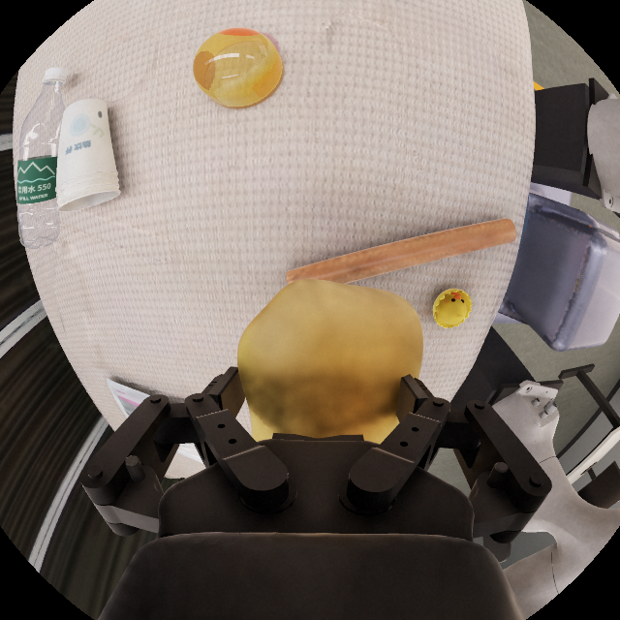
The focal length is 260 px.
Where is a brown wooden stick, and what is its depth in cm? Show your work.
Position in the image: (368, 258)
Edges: (397, 241), (404, 268)
Size in the image = √((404 - 397)² + (268 - 241)²) = 28 px
Physical size ≈ 2.5 cm
Distance = focal length × physical size / size in the image = 260 × 2.5 / 28 = 23.2 cm
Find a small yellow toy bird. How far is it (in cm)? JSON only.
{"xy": [452, 315], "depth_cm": 23.7}
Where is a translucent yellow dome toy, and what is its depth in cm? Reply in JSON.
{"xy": [253, 55], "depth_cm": 11.6}
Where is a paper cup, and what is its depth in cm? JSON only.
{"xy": [87, 190], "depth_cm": 15.3}
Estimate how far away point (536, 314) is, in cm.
32.2
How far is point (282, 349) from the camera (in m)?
0.110
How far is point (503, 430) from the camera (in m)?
0.069
